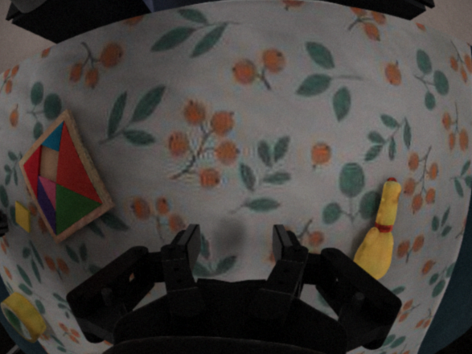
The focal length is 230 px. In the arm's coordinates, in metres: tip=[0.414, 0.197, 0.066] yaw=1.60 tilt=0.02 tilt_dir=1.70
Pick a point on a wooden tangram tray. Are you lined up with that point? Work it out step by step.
Wooden tangram tray: at (51, 158)
Where the gripper would land: (236, 214)
Gap right in the picture ~ -0.218 m
Gap up in the picture ~ 0.055 m
Picture right, in the arm's axes = (cos(yaw), sin(yaw)) = (cos(1.60), sin(1.60)) = (-0.029, 1.000)
Picture up, in the arm's axes = (-sin(yaw), cos(yaw)) = (-1.000, -0.029)
Move = gap right * picture right + gap up * picture up = -0.218 * (-0.029, 1.000) + 0.055 * (-1.000, -0.029) = (-0.049, -0.220) m
New position = tip + move = (0.414, 0.197) + (-0.049, -0.220) = (0.365, -0.023) m
Length of the move = sqrt((-0.049)**2 + (-0.220)**2) = 0.225 m
Lined up (within 0.02 m)? 0.225 >= 0.02, so no
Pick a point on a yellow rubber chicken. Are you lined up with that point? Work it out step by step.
Yellow rubber chicken: at (382, 248)
Where the gripper would land: (236, 214)
Gap right in the picture ~ 0.148 m
Gap up in the picture ~ -0.034 m
Picture right, in the arm's axes = (cos(yaw), sin(yaw)) = (cos(1.60), sin(1.60)) = (-0.029, 1.000)
Picture up, in the arm's axes = (-sin(yaw), cos(yaw)) = (-1.000, -0.029)
Move = gap right * picture right + gap up * picture up = 0.148 * (-0.029, 1.000) + (-0.034) * (-1.000, -0.029) = (0.030, 0.149) m
New position = tip + move = (0.414, 0.197) + (0.030, 0.149) = (0.444, 0.346) m
Length of the move = sqrt(0.030**2 + 0.149**2) = 0.152 m
Lined up (within 0.02 m)? 0.152 >= 0.02, so no
